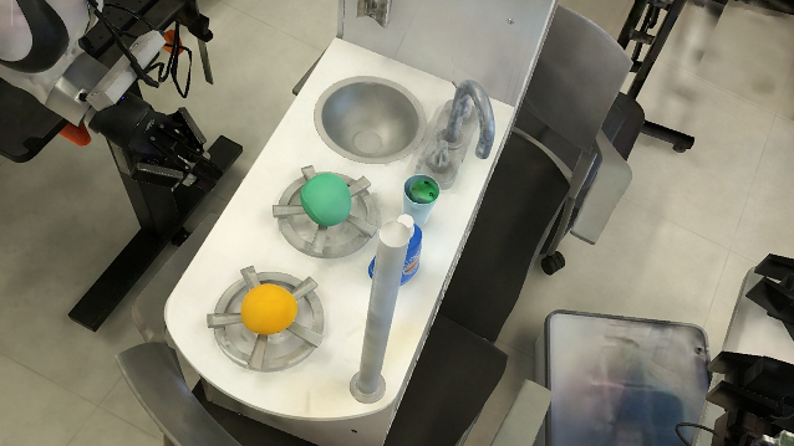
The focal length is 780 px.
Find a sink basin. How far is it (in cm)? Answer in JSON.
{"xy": [377, 111], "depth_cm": 119.7}
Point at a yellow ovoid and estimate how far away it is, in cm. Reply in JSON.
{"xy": [264, 307], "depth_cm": 88.9}
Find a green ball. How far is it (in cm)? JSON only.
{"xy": [326, 190], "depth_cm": 97.9}
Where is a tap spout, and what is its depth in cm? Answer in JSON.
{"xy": [456, 112], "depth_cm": 105.8}
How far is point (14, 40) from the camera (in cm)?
85.3
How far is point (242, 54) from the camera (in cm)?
229.5
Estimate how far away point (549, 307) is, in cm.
205.1
